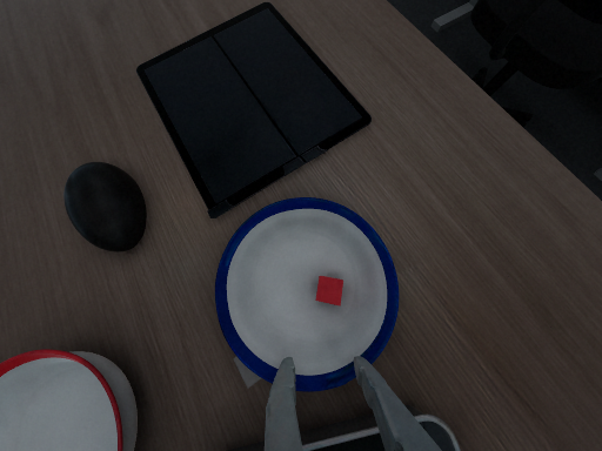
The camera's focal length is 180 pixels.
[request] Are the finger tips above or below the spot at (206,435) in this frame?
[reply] above
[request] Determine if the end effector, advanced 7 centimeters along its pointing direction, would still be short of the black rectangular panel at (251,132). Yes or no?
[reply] yes
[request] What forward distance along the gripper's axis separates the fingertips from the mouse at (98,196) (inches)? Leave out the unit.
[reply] 3
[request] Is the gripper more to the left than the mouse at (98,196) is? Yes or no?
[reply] no
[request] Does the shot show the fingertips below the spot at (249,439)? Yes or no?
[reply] no
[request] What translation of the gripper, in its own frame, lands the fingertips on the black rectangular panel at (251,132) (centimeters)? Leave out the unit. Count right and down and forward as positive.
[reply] -7, -16, 14
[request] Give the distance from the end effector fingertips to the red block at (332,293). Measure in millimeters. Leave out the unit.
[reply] 48
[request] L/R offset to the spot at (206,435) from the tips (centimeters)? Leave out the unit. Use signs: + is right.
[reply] -9
